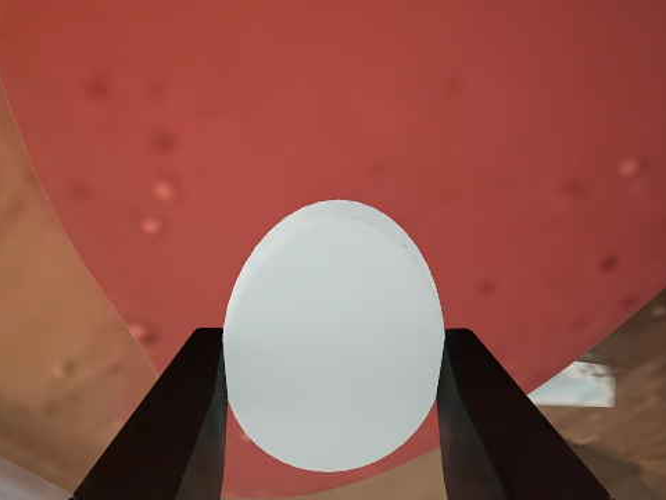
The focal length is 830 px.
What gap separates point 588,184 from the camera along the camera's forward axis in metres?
0.117

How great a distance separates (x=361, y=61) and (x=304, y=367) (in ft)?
0.138

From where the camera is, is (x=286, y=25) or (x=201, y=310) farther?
(x=201, y=310)

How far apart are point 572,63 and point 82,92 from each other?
0.062m

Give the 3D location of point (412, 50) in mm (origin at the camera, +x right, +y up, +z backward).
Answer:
(10, 25, -103)

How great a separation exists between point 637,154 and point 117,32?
7.0 cm

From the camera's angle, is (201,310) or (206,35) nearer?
(206,35)

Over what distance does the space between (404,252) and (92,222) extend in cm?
4.5

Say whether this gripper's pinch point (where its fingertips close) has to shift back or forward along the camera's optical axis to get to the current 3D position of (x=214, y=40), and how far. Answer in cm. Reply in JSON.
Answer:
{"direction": "back", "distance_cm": 1.9}

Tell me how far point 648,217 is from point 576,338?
0.025 m

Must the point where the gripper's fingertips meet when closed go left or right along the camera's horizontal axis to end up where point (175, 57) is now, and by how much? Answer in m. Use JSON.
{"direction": "left", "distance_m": 0.018}

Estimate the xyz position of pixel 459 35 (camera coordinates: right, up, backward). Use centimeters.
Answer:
(1.5, 2.6, -10.2)

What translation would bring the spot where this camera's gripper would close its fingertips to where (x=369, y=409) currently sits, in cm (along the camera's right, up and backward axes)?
(0.7, -0.8, -0.2)

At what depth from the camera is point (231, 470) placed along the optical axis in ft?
0.502

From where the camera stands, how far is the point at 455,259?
0.408ft

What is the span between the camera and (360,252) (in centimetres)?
10.2

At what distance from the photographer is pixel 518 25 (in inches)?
4.01

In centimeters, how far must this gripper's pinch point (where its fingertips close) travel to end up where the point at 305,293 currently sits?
1.7

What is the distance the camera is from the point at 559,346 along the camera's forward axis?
137 millimetres

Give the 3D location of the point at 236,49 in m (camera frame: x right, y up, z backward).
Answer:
(-0.012, 0.024, -0.101)

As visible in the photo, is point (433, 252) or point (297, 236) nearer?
point (297, 236)

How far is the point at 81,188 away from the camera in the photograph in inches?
4.43

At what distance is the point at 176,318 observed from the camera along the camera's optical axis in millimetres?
129

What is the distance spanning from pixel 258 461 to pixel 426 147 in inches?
2.79

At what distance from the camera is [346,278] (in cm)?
10.5
